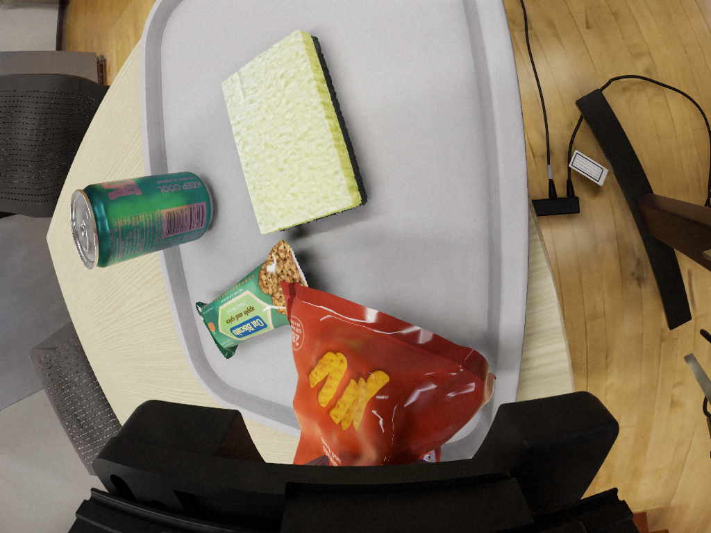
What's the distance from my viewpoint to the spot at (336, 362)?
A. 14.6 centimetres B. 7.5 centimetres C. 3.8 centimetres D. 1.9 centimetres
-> A
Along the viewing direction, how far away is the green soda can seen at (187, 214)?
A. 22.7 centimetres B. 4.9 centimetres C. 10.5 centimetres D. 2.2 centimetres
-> A
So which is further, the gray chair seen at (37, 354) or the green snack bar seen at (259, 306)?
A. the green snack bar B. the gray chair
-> B
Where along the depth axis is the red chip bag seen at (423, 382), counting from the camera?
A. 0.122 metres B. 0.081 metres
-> A
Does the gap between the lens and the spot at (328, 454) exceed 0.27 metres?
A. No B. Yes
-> A
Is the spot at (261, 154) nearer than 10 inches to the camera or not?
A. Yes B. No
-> A
